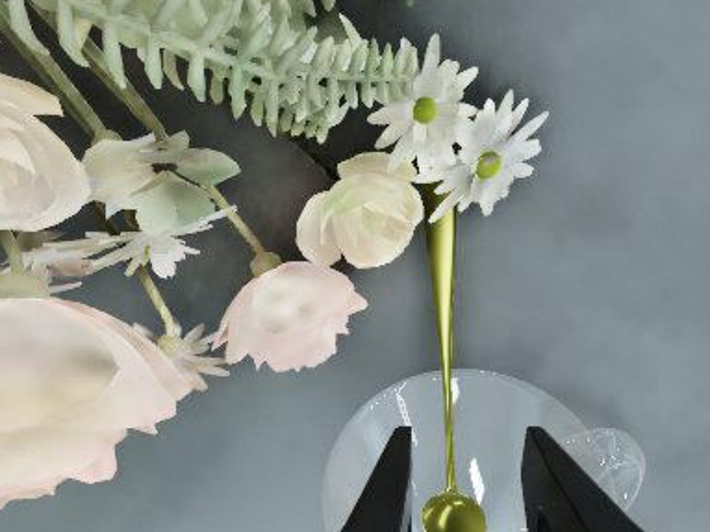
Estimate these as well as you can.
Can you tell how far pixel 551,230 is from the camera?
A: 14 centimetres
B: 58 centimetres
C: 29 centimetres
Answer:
A
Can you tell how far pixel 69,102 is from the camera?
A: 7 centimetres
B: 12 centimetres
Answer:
B
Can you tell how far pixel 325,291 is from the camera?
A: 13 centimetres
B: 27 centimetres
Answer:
A
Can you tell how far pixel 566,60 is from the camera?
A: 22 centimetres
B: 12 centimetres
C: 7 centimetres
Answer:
B
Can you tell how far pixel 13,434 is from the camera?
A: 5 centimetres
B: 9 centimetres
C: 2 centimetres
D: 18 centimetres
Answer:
B
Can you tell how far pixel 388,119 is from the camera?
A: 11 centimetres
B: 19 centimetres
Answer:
A
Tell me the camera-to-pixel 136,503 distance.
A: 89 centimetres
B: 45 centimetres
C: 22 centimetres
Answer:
C
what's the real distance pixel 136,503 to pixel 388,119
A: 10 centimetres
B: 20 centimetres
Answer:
B
